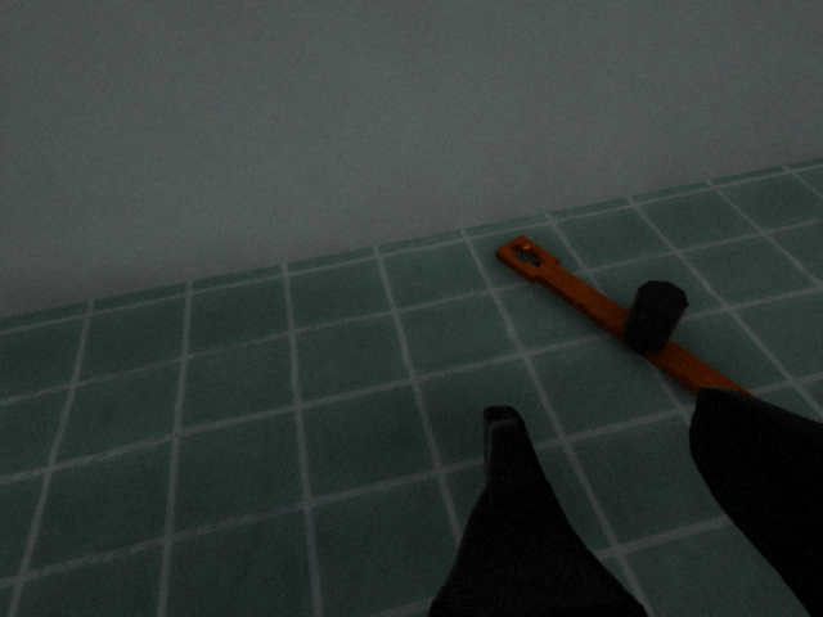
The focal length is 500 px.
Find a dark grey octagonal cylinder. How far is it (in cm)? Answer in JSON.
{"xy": [653, 311], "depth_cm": 18.2}
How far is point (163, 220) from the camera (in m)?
0.224
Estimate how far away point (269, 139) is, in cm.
20.7
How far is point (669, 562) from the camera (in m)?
0.153
